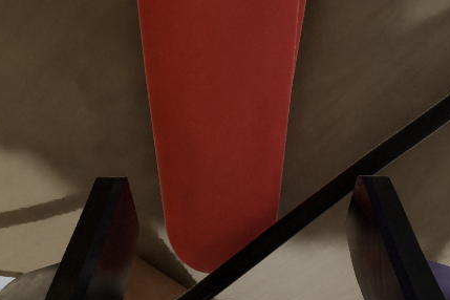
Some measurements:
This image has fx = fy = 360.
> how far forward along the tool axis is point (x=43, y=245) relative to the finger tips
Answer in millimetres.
33
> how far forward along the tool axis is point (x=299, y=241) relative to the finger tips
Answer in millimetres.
36
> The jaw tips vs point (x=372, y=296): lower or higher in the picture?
higher
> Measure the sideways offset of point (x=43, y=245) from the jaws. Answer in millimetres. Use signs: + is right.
-93
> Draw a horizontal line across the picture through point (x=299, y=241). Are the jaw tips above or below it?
above
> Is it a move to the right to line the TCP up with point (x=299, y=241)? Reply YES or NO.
YES
